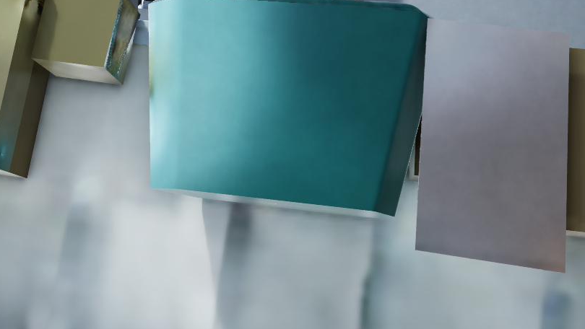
Operator: Distance of the small brown carton at column 87, row 22 relative to the teal package at column 294, row 138? (Unit: cm) No need to be exact. Number only.
Robot: 27
Operator: What's the distance from my viewpoint to the teal package at column 294, row 138? (Unit: cm) No need to be exact. Number only.
Robot: 60
Operator: What's the z-distance of pixel column 172, row 10 from the camera? (Unit: cm) No need to be exact. Number only.
Robot: 64
Operator: How much distance separates the camera from the small brown carton at column 87, row 22? (Unit: cm) No need to be exact. Number only.
Robot: 67
Operator: Depth reading at pixel column 41, row 117? (Unit: cm) No need to be exact. Number only.
Robot: 72
